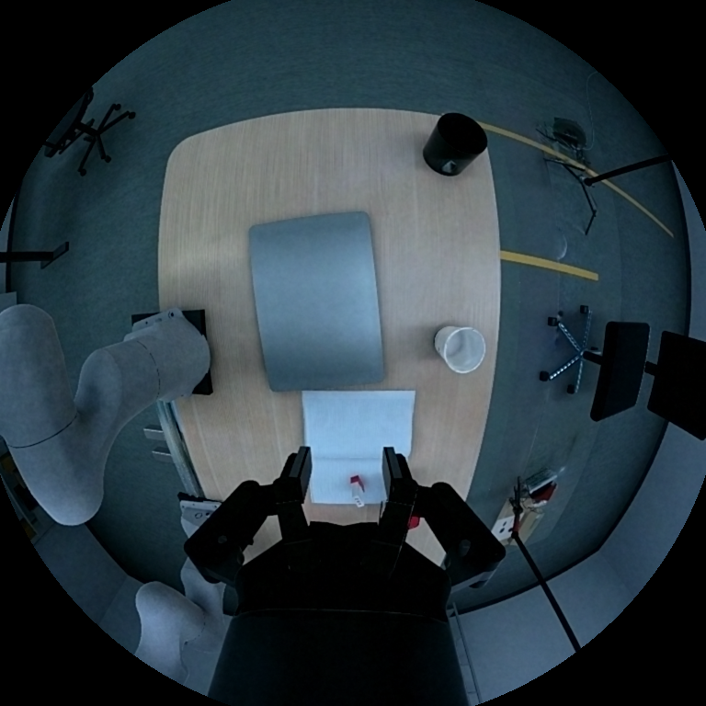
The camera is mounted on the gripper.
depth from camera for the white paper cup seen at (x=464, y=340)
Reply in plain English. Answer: 43.9 centimetres, roughly.
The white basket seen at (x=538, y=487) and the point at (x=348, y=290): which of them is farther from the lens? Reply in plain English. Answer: The white basket seen at (x=538, y=487) is farther.
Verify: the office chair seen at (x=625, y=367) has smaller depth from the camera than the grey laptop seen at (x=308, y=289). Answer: No
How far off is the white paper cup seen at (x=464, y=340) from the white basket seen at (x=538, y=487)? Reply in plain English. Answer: 168.3 centimetres or so.
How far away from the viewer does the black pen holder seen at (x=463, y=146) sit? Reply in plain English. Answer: It's about 34.8 centimetres away.
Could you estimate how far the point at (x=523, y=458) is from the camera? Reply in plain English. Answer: That's 136.6 centimetres.
